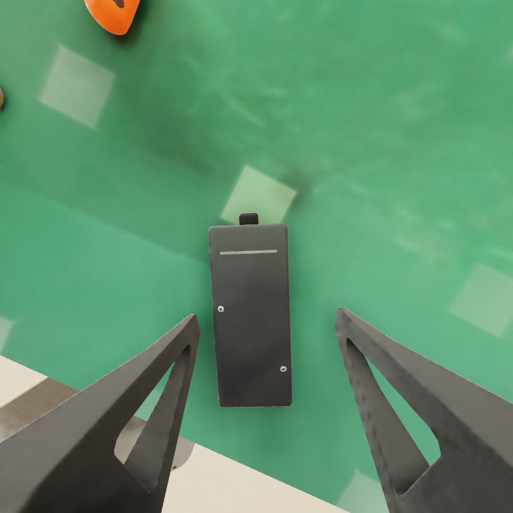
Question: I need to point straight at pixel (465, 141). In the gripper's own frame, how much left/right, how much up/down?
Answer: To center pixel (465, 141) on the tool axis, the gripper moves 12.9 cm right and 8.5 cm up.

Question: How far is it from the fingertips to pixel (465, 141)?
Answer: About 17.1 cm.

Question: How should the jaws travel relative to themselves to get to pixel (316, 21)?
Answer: Move 3.1 cm right, 15.1 cm up and 10.5 cm forward.

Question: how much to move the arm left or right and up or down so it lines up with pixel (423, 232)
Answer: Move the gripper 10.7 cm right and 3.0 cm up.

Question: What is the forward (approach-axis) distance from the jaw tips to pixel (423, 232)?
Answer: Something like 5.1 cm.

